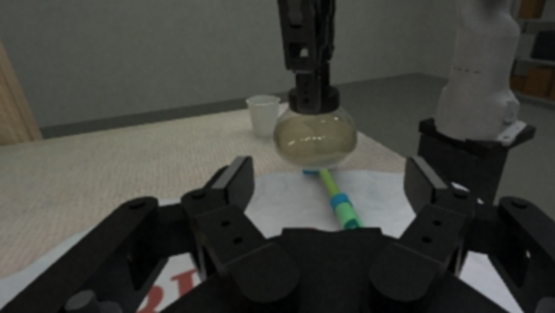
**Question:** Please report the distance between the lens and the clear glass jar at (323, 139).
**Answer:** ~27 centimetres

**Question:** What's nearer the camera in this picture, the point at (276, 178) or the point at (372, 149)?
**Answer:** The point at (276, 178)

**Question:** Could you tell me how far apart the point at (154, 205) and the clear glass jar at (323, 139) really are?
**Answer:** ~19 centimetres

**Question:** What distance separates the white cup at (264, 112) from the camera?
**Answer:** ~60 centimetres

